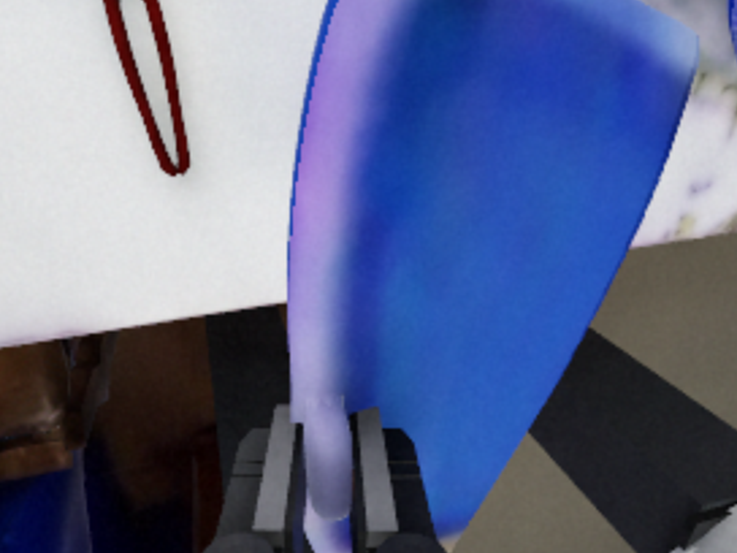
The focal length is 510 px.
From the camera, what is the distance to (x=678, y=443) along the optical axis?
63.7 cm

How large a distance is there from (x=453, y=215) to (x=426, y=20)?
3.1 cm

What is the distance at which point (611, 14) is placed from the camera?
0.335 feet

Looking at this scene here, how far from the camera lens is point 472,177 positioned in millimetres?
97

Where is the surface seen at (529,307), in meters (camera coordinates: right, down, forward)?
(0.036, 0.009, 0.119)

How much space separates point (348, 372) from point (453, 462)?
0.057m

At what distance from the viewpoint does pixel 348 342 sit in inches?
3.86

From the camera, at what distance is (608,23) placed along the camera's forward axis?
0.102 metres

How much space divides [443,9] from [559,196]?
0.043m

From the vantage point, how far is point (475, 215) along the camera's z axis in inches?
3.95

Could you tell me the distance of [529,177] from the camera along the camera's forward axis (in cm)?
10.3

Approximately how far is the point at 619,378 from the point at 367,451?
0.772m

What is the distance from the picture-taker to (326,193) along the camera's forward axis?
0.281ft

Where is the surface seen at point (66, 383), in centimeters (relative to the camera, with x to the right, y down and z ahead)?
(-38.0, 13.9, 59.7)

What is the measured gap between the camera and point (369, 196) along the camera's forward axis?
0.089m

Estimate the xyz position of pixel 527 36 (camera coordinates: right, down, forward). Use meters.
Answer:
(0.026, -0.038, 0.094)
